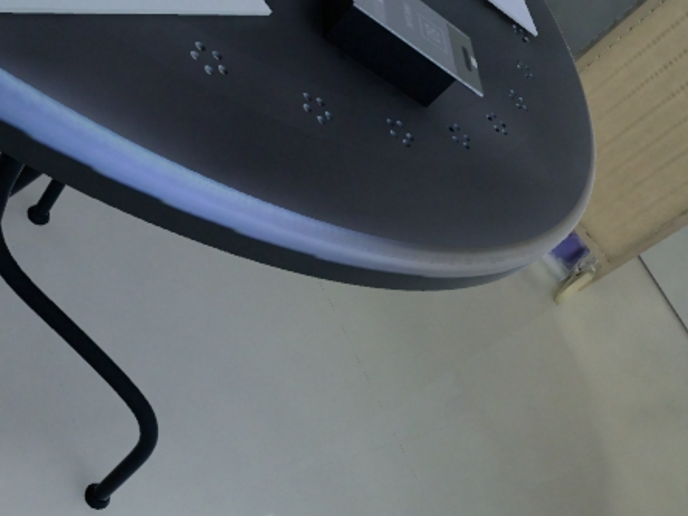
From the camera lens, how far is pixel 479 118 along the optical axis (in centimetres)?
44.7

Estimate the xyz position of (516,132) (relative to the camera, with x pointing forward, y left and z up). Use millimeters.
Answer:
(473, -100, 73)

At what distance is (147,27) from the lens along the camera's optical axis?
285 mm

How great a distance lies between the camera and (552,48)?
0.623m

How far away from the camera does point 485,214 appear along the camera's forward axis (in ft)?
1.256

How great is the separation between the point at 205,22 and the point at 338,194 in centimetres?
8.9

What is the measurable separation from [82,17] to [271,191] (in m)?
0.088

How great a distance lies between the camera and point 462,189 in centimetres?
38.2

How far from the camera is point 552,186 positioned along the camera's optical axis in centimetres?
46.1

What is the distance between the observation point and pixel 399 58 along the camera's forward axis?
0.383 metres

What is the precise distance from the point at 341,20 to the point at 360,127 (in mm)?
56

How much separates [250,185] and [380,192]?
0.074m

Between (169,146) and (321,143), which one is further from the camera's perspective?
(321,143)

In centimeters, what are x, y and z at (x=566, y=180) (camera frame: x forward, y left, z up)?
(48.2, -13.1, 4.5)

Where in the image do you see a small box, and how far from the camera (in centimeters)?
(423,39), 39.2 centimeters

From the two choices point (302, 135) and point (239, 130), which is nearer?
point (239, 130)

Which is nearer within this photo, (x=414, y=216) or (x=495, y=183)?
(x=414, y=216)

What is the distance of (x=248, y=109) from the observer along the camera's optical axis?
0.298m
